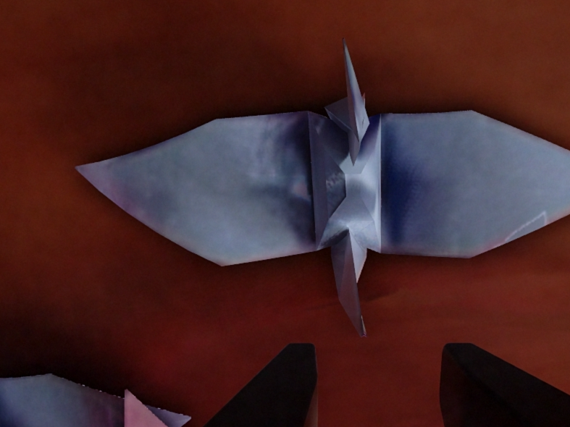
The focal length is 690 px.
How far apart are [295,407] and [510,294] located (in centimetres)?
12.3

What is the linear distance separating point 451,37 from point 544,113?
0.030 m

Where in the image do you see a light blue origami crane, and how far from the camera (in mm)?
(460, 179), 160 mm

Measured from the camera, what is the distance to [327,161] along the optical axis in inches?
6.25

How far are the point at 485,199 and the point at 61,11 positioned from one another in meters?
0.115

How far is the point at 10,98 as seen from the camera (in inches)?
7.15

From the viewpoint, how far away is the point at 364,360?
189 millimetres

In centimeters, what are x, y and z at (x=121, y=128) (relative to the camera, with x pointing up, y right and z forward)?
(2.2, -4.3, 18.1)

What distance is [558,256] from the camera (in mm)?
182

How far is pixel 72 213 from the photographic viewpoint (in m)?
0.186

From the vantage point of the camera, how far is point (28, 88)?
7.12 inches

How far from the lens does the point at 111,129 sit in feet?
0.596

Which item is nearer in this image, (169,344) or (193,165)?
(193,165)

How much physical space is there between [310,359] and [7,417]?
0.126 metres

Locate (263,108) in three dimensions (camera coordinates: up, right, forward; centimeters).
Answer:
(2.7, -0.5, 17.9)

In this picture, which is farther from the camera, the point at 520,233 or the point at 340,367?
the point at 340,367

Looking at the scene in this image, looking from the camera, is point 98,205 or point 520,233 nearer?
point 520,233

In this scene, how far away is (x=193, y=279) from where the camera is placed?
0.615 feet
